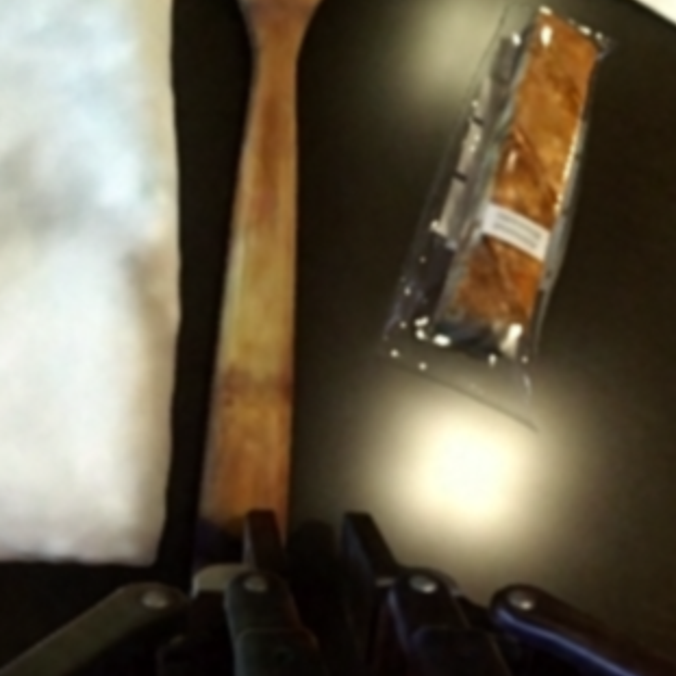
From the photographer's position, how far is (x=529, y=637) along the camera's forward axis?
0.12 m

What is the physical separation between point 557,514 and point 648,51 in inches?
7.59

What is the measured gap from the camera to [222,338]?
18.2 cm

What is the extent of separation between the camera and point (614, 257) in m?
0.23

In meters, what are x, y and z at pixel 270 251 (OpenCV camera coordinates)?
(-0.018, -0.024, 0.190)

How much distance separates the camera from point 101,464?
0.514ft

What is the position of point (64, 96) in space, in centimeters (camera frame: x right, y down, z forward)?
(-7.5, -7.4, 18.7)

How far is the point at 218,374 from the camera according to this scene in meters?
0.18

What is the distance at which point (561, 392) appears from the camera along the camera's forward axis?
208 mm

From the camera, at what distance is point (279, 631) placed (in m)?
0.10

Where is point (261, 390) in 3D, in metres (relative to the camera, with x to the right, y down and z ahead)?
(-0.019, 0.013, 0.179)

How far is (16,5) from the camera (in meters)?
0.19

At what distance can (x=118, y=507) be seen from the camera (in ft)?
0.50

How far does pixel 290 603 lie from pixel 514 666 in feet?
0.15
